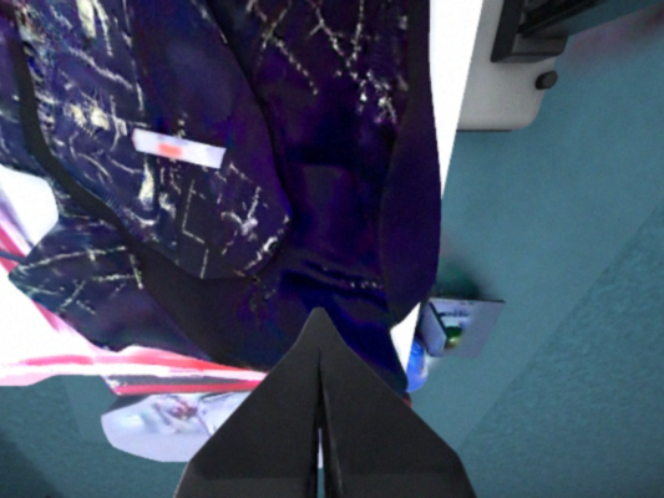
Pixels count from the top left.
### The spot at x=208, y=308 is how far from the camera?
244 millimetres.

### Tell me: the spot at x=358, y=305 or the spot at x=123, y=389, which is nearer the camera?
The spot at x=358, y=305.

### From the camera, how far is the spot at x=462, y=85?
192 millimetres.

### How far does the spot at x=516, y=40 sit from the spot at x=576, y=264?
1092 millimetres.

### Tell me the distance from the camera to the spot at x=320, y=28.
161 millimetres.

